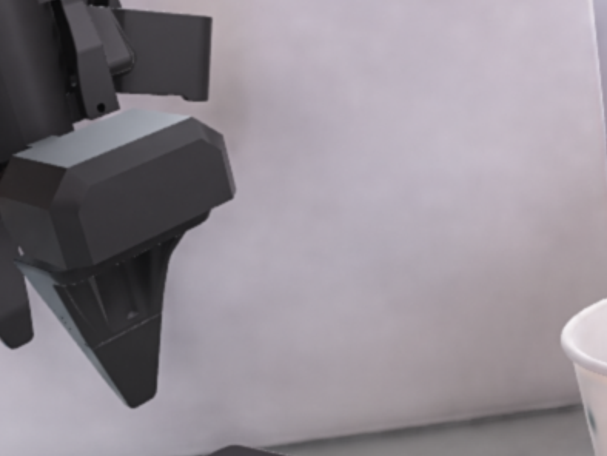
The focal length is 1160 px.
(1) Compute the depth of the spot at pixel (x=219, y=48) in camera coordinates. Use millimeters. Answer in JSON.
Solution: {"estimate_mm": 512}
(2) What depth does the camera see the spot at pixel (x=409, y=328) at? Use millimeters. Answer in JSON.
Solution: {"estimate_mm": 524}
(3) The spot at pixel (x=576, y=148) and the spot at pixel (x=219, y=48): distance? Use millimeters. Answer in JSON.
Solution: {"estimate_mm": 165}
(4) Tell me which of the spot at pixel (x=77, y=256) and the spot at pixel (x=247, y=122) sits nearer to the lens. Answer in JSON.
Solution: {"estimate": "spot at pixel (x=77, y=256)"}
